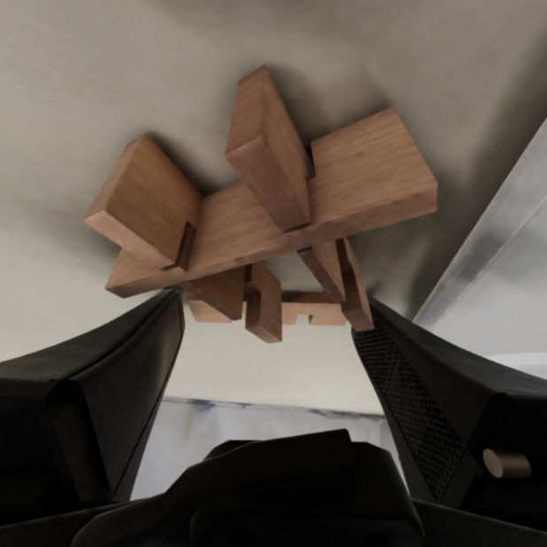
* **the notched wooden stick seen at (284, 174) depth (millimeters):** 37
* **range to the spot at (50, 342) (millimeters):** 184
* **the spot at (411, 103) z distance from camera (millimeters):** 52
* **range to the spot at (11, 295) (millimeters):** 123
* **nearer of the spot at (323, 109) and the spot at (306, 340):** spot at (323, 109)
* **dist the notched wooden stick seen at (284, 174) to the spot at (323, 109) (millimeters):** 27
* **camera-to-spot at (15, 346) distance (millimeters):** 192
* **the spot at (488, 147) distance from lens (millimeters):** 61
